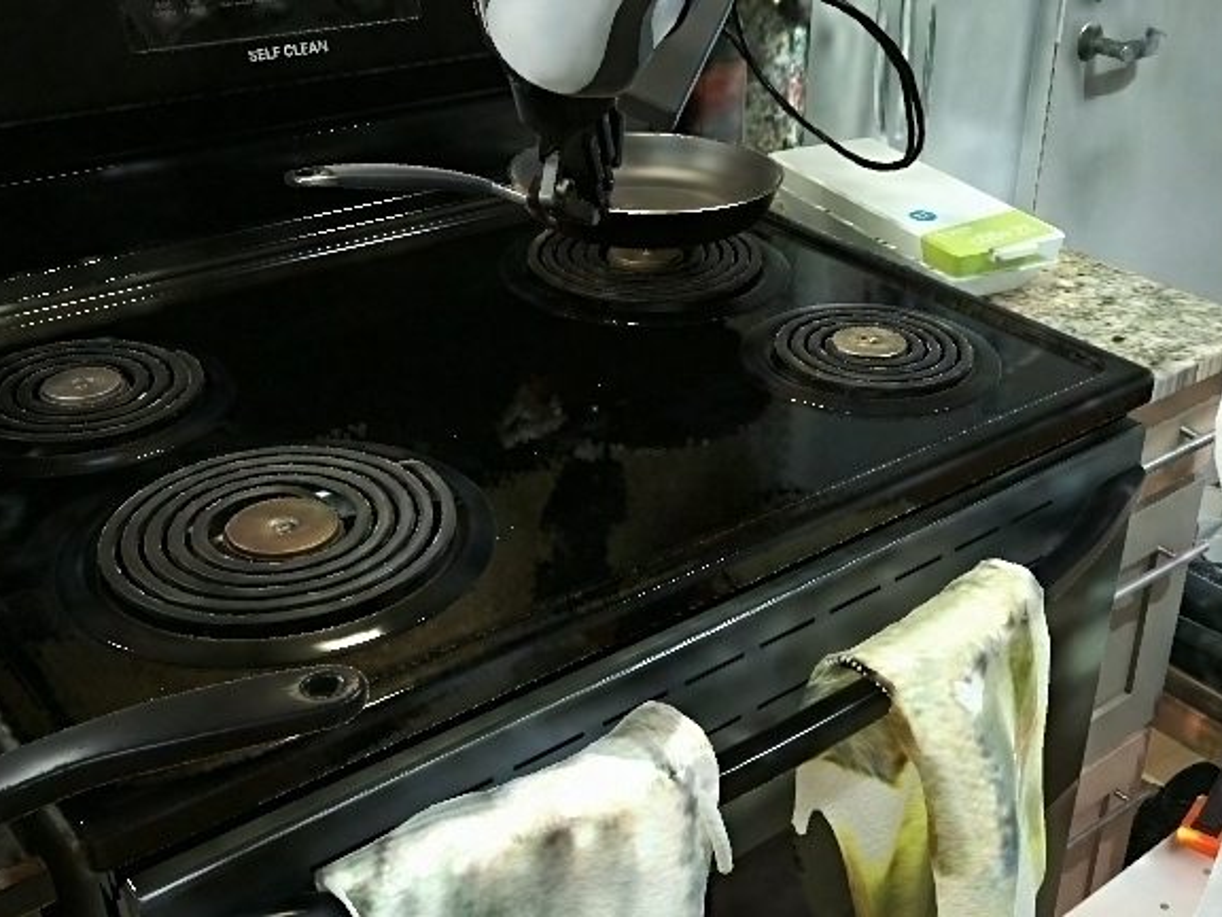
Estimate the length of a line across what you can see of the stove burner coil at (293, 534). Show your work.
Real size ≈ 18.9 cm
Edge pixels: (100, 563), (455, 510)
Apparent size = sqrt((455 - 100)^2 + (563 - 510)^2) = 359 px
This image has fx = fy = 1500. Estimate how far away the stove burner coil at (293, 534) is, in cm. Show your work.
Depth = focal length * real size / apparent size = 1500 * 18.9 / 359 = 79.0 cm
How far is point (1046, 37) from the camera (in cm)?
196.4
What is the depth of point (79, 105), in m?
1.053
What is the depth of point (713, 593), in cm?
84.3
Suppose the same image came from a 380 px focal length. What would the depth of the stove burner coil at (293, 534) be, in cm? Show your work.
Depth = focal length * real size / apparent size = 380 * 18.9 / 359 = 20.0 cm
